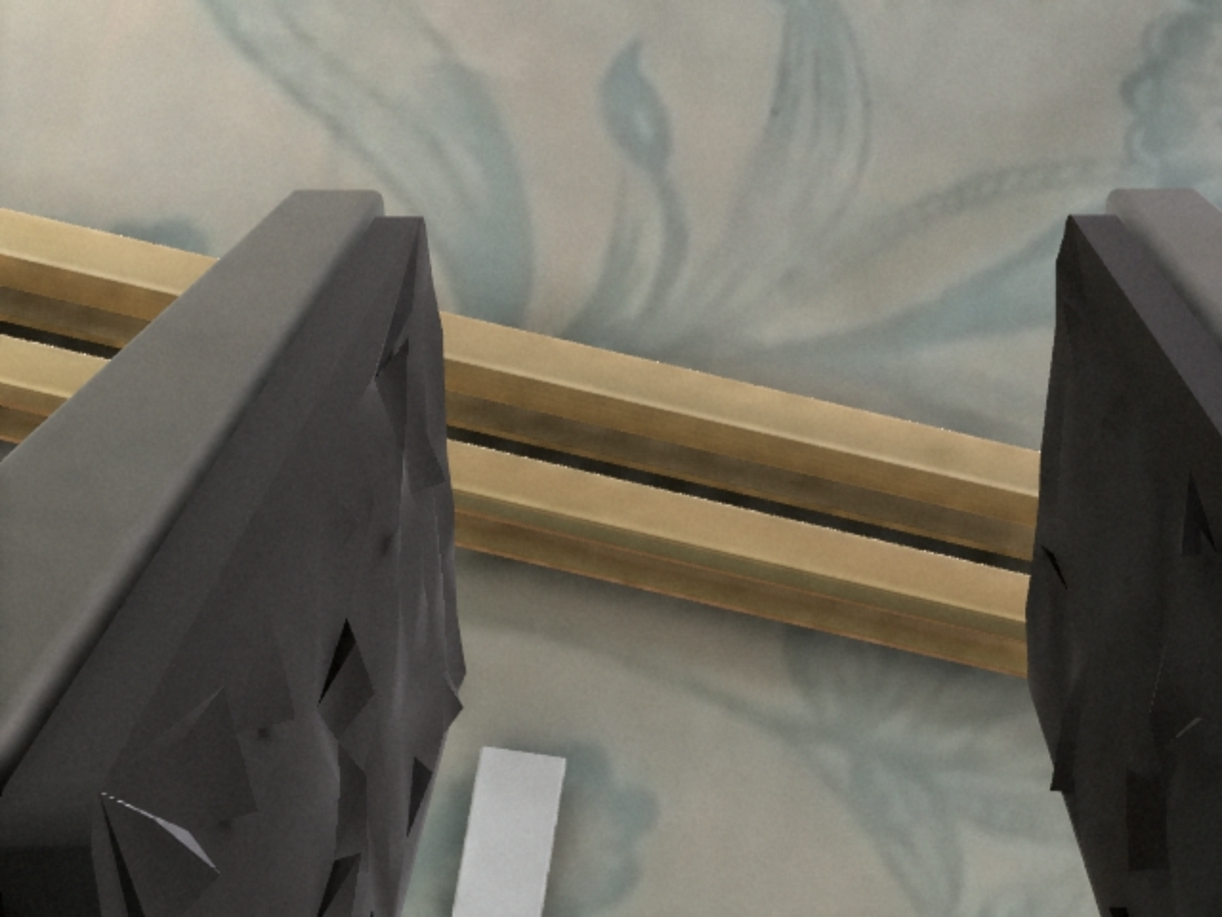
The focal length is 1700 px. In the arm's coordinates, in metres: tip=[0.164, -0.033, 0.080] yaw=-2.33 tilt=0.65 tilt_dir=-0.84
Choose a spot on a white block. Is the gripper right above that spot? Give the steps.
White block: pixel (526, 814)
Spot straight below the gripper: (660, 698)
Error right in the picture ≈ -0.016 m
Error up in the picture ≈ -0.014 m
Picture right, in the arm's axes = (cos(yaw), sin(yaw)) = (cos(-2.33), sin(-2.33)) = (-0.688, -0.725)
Picture up, in the arm's axes = (-sin(yaw), cos(yaw)) = (0.725, -0.688)
Move = error right × picture right + error up × picture up = -0.016 × (-0.688, -0.725) + (-0.014) × (0.725, -0.688) = (0.001, 0.021) m
New position = tip + move = (0.164, -0.033) + (0.001, 0.021) = (0.165, -0.012) m
Length of the move = √(0.001² + 0.021²) = 0.021 m
Lined up (within 0.02 m)? 0.021 ≥ 0.02, so no
